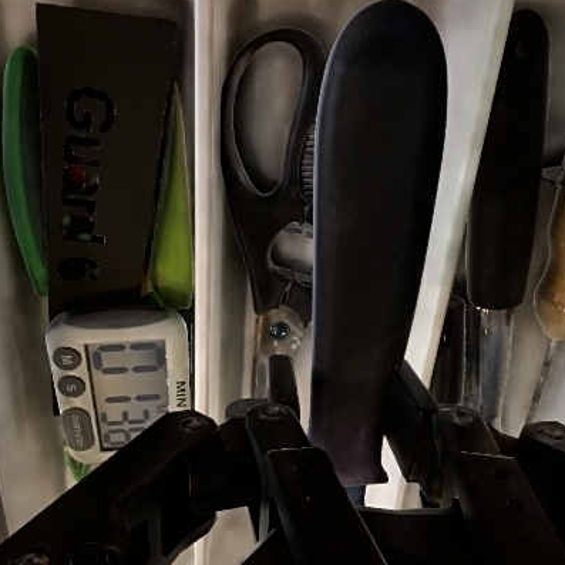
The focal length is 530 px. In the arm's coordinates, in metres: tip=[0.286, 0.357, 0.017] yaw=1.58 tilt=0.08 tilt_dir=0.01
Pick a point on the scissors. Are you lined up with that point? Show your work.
Scissors: at (249, 215)
Where the gripper would land: (308, 301)
Error right in the image ≈ -0.028 m
Error up in the image ≈ 0.037 m
Image right, in the arm's axes = (cos(yaw), sin(yaw)) = (cos(1.58), sin(1.58)) = (-0.009, 1.000)
Image up, in the arm's axes = (-sin(yaw), cos(yaw)) = (-1.000, -0.009)
Move = error right * image right + error up * image up = -0.028 * (-0.009, 1.000) + 0.037 * (-1.000, -0.009) = (-0.037, -0.028) m
Target = tip + move = (0.286, 0.357) + (-0.037, -0.028) = (0.249, 0.329) m
Length of the move = sqrt((-0.037)^2 + (-0.028)^2) = 0.046 m
Lined up (within 0.02 m)? 0.046 >= 0.02, so no
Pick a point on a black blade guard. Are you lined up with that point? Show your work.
Black blade guard: at (94, 104)
Where the gripper would land: (308, 301)
Error right in the image ≈ -0.086 m
Error up in the image ≈ 0.078 m
Image right, in the arm's axes = (cos(yaw), sin(yaw)) = (cos(1.58), sin(1.58)) = (-0.009, 1.000)
Image up, in the arm's axes = (-sin(yaw), cos(yaw)) = (-1.000, -0.009)
Move = error right * image right + error up * image up = -0.086 * (-0.009, 1.000) + 0.078 * (-1.000, -0.009) = (-0.077, -0.087) m
Target = tip + move = (0.286, 0.357) + (-0.077, -0.087) = (0.209, 0.270) m
Length of the move = sqrt((-0.077)^2 + (-0.087)^2) = 0.116 m
Lined up (within 0.02 m)? 0.116 >= 0.02, so no
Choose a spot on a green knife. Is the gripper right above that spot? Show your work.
Green knife: at (162, 278)
Where the gripper would land: (308, 301)
Error right in the image ≈ -0.066 m
Error up in the image ≈ 0.008 m
Image right, in the arm's axes = (cos(yaw), sin(yaw)) = (cos(1.58), sin(1.58)) = (-0.009, 1.000)
Image up, in the arm's axes = (-sin(yaw), cos(yaw)) = (-1.000, -0.009)
Move = error right * image right + error up * image up = -0.066 * (-0.009, 1.000) + 0.008 * (-1.000, -0.009) = (-0.007, -0.066) m
Target = tip + move = (0.286, 0.357) + (-0.007, -0.066) = (0.279, 0.291) m
Length of the move = sqrt((-0.007)^2 + (-0.066)^2) = 0.066 m
Lined up (within 0.02 m)? 0.066 >= 0.02, so no
